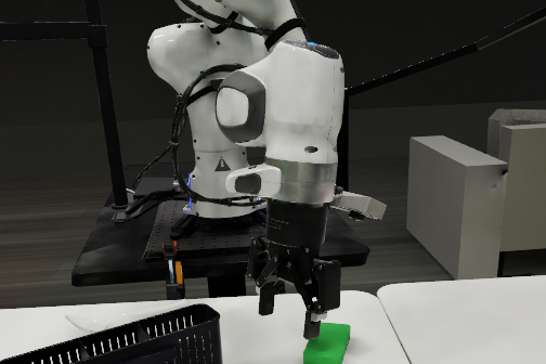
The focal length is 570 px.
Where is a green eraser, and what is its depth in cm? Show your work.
Position in the image: (329, 339)
Endpoints: (306, 343), (346, 347)
Size in the image = sqrt((346 - 306)^2 + (347 - 343)^2) = 40 px
Actual size: about 5.8 cm
Distance from the camera = focal length * actual size / size in the image = 570 * 5.8 / 40 = 82.7 cm
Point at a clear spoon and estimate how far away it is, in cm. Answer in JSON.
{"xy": [95, 327], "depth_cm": 94.9}
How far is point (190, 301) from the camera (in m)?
1.035
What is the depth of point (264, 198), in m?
0.742
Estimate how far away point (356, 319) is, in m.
0.947
